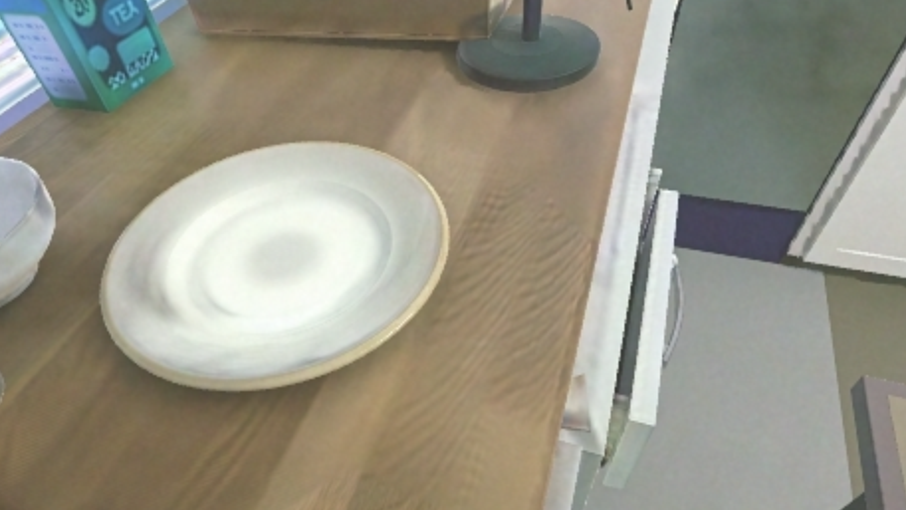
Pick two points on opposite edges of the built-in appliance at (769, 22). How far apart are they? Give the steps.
True span ≈ 45.9 cm
Edge pixels: (681, 0), (896, 55)
Span in the image = sqrt((896 - 681)^2 + (55 - 0)^2) = 222 px
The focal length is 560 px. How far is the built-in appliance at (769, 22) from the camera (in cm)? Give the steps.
Distance = focal length * true span / span in the image = 560 * 45.9 / 222 = 115.8 cm
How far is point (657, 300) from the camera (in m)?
0.472
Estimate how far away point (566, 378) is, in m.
0.350
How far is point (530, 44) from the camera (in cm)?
59.4
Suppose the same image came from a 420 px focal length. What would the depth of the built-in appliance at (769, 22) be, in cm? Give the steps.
Distance = focal length * true span / span in the image = 420 * 45.9 / 222 = 86.8 cm
